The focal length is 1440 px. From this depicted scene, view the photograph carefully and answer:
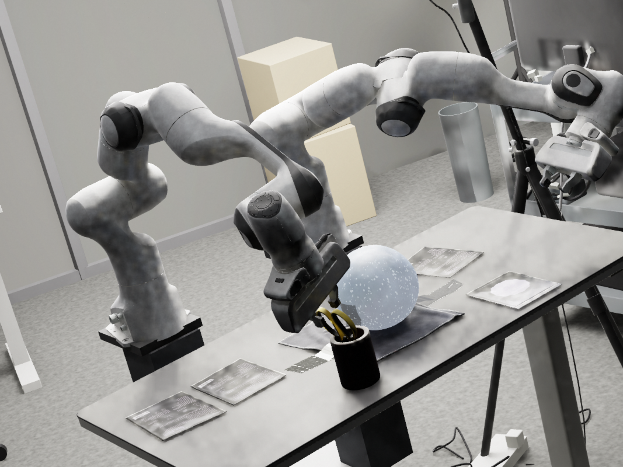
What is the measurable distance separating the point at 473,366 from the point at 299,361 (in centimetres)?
173.3

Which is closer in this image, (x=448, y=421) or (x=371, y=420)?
(x=371, y=420)

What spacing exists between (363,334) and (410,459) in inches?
56.65

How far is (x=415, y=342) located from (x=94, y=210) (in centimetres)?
77.0

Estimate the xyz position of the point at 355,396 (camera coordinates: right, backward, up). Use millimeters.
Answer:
(88, -2849, -322)

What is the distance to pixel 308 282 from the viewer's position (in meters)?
2.754

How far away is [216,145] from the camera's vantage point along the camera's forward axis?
111.98 inches

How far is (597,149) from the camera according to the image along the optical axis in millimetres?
3104

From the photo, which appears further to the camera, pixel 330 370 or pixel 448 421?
pixel 448 421

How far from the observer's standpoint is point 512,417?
4323 millimetres

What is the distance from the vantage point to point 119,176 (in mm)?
3157

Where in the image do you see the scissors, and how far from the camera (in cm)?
[334, 321], 283.4 cm

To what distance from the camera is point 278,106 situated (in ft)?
11.462

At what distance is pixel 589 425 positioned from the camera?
4167 mm

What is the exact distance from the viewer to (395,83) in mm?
3295

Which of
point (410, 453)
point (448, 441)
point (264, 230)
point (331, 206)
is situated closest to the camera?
point (264, 230)

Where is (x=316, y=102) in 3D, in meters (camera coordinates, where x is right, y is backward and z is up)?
(0.011, -3.382, 0.307)

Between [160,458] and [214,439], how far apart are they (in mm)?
110

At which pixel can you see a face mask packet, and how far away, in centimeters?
[512, 295], 310.1 centimeters
